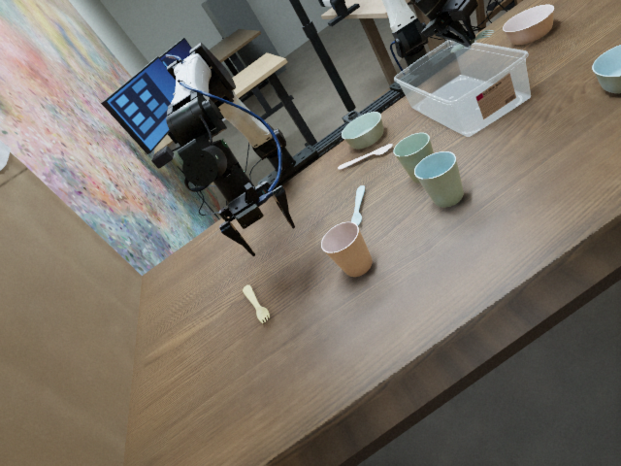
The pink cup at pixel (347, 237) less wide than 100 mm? Yes
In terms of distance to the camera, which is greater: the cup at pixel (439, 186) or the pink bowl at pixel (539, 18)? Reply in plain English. The pink bowl is further away.
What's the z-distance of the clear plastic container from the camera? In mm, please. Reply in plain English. The depth is 1036 mm.
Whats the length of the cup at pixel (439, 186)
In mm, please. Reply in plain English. Around 101 mm, longest side.
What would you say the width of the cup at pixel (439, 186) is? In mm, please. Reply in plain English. I'd say 68 mm.
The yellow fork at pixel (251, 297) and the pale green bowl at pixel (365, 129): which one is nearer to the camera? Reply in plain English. The yellow fork is nearer the lens.
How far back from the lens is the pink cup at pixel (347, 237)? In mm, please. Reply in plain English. Close to 773 mm.
